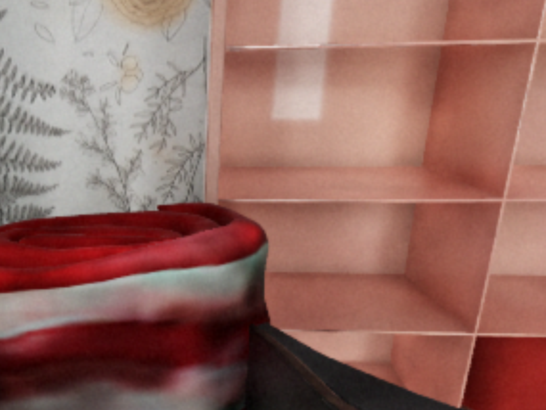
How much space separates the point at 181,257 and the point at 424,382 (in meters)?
0.220

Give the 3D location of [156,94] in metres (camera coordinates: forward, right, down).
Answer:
(0.276, -0.062, -0.057)

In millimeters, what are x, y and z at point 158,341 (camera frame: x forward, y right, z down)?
(121, -27, 32)

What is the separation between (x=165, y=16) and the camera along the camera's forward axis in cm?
26.8

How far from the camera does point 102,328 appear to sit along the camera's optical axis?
117 mm

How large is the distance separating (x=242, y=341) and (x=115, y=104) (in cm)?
18.1

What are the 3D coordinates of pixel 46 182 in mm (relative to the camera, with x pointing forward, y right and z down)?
(274, -123, -12)

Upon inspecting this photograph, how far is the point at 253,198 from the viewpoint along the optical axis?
0.759 feet

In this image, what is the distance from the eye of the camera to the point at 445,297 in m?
0.290

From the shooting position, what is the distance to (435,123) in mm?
303

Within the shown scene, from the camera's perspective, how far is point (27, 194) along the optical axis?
0.273m

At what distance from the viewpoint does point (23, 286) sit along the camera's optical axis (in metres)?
0.111

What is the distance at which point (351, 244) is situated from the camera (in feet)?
1.046

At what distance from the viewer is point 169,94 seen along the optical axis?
0.912 feet
